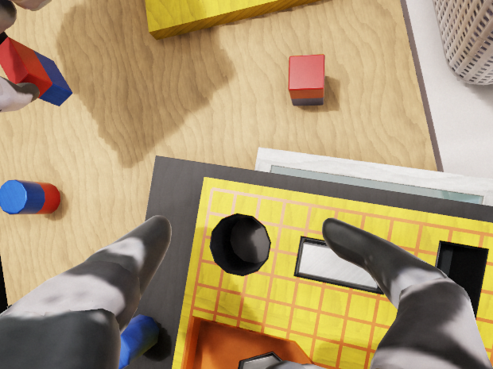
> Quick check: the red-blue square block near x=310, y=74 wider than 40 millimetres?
no
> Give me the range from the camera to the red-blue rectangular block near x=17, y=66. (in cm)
roughly 20.3 centimetres
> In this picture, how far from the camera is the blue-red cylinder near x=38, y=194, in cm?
roughly 24.6 centimetres
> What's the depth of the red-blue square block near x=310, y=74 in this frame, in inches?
roughly 7.8 inches
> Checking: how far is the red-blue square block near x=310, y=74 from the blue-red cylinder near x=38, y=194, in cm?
roughly 16.8 centimetres
